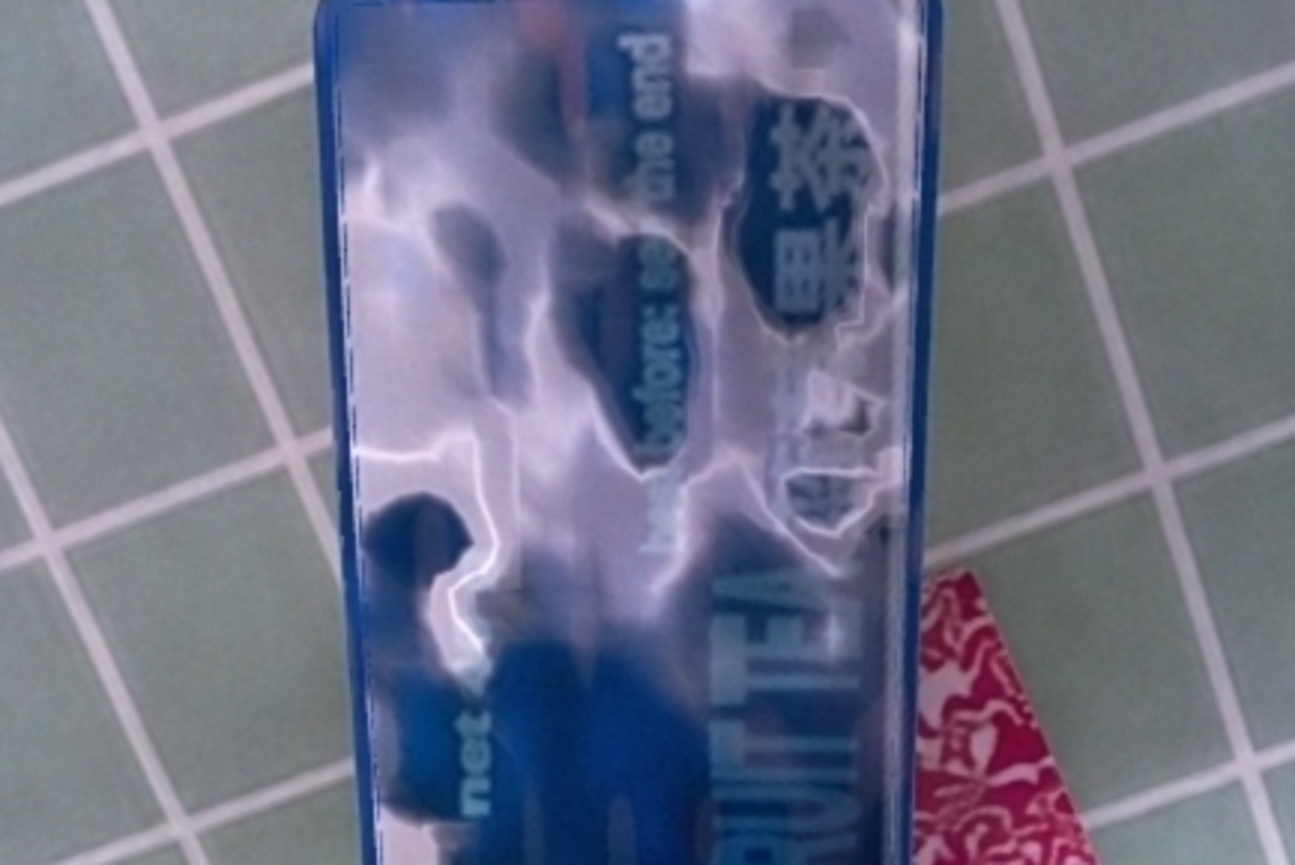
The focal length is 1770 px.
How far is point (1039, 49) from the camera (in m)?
0.243
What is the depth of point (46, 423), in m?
0.255
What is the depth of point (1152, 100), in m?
0.244
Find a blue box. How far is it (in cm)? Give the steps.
Location: (668, 219)
Edge pixels: (344, 598), (920, 598)
Span in the image = 920 - 344 = 576 px
Physical span: about 4.9 cm
Distance = focal length * physical span / span in the image = 1770 * 4.9 / 576 = 15.1 cm
